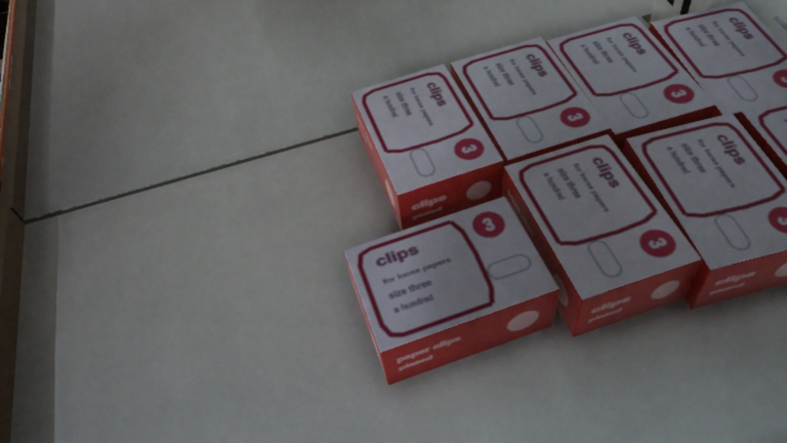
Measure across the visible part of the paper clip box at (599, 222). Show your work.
Actual size ≈ 5.8 cm
Opposite edges: (564, 147), (643, 313)
Size in pixels = √((643 − 564)² + (313 − 147)²) = 184 px
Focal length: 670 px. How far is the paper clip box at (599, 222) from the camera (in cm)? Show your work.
Distance = focal length × actual size / size in pixels = 670 × 5.8 / 184 = 21.1 cm
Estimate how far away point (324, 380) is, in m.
0.205
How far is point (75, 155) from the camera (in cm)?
27.8
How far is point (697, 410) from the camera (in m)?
0.188
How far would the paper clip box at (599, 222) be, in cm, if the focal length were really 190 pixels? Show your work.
Distance = focal length × actual size / size in pixels = 190 × 5.8 / 184 = 6.0 cm
